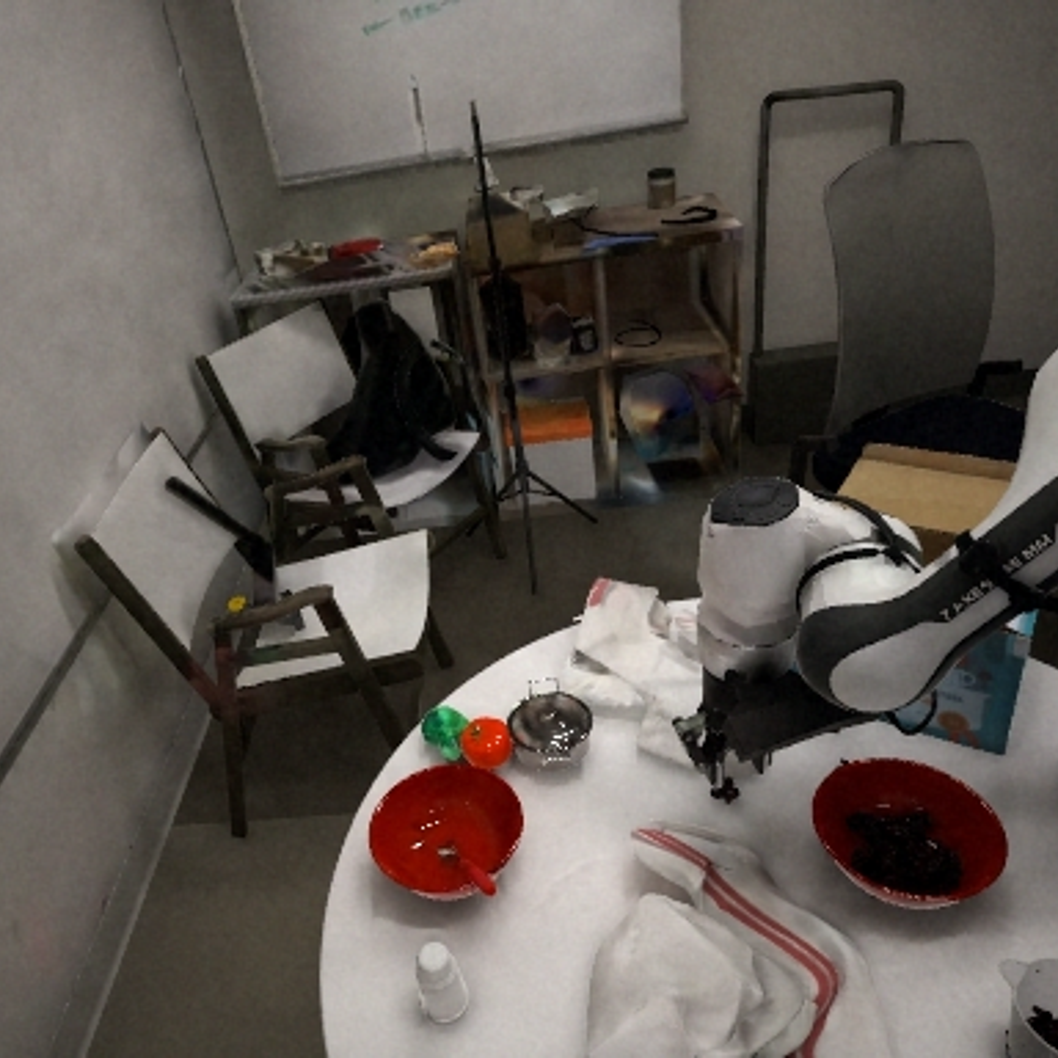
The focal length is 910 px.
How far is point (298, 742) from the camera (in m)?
2.20
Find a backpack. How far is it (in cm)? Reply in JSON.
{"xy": [389, 392], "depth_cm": 234.0}
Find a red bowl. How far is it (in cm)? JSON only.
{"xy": [442, 811], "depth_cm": 100.0}
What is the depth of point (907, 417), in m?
2.06
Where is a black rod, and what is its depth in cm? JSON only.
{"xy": [265, 566], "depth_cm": 205.9}
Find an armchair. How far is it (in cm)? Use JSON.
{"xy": [384, 618], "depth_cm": 191.7}
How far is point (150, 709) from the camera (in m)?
2.02
